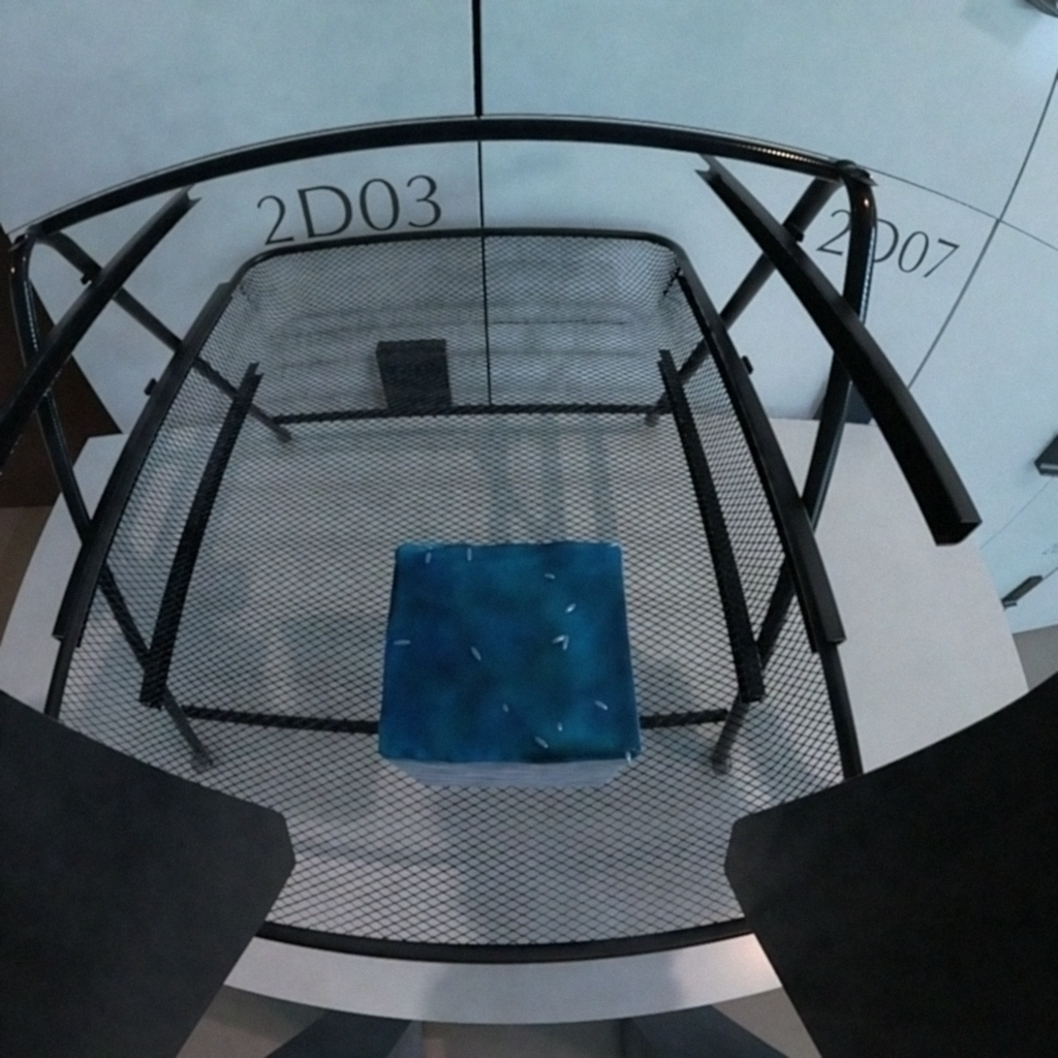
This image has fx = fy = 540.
Give your best guess for how wide the blue cube is. Reply in plain English. Around 0.06 m, I'd say.
What's the length of the vector from the black mesh rack at (870, 370) to the blue cube at (471, 640)? Reply in plain English. Somewhere around 0.13 m.
